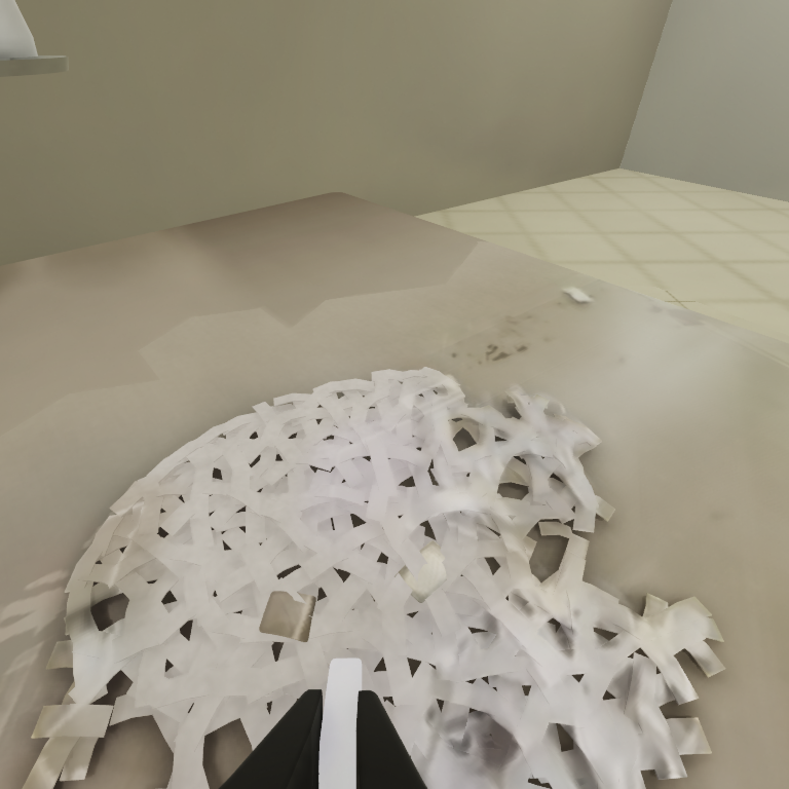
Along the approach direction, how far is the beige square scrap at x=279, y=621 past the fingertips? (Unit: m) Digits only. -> 0.033
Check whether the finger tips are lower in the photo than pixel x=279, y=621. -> yes
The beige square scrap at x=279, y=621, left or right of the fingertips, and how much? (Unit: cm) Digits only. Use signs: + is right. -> -1.8
